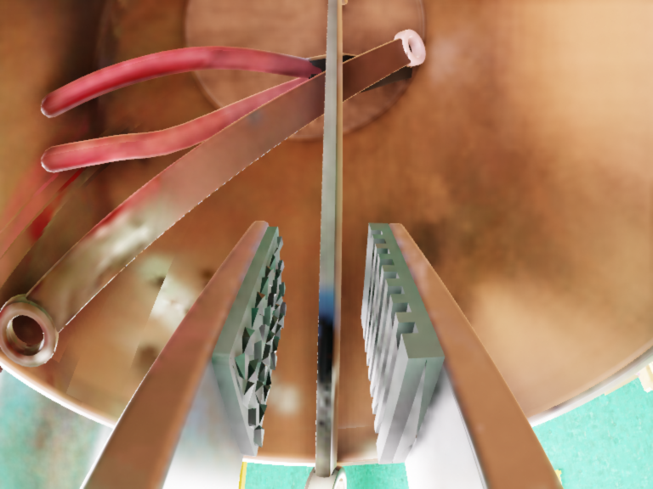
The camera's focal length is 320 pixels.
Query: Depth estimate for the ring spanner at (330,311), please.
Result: 7.0 centimeters
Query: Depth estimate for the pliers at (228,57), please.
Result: 7.9 centimeters
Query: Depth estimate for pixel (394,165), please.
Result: 12.4 centimeters
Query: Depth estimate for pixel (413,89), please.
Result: 13.4 centimeters
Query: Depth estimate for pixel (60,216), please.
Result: 7.1 centimeters
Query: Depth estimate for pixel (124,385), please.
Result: 7.0 centimeters
